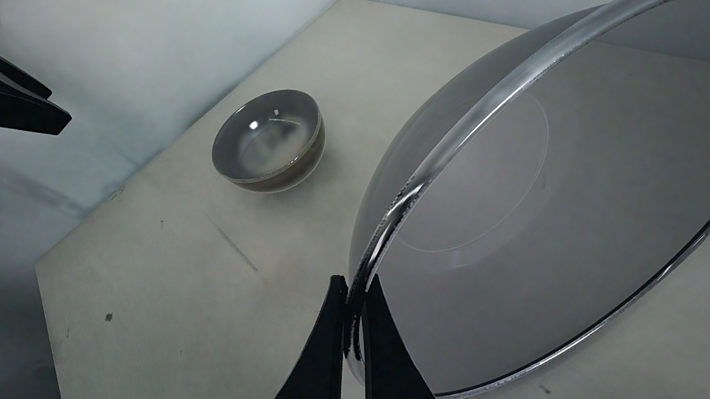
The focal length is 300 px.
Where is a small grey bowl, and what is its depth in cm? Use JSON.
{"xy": [296, 138], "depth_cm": 37.3}
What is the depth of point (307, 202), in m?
0.359
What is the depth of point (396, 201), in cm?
7.9
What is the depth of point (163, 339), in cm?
32.0
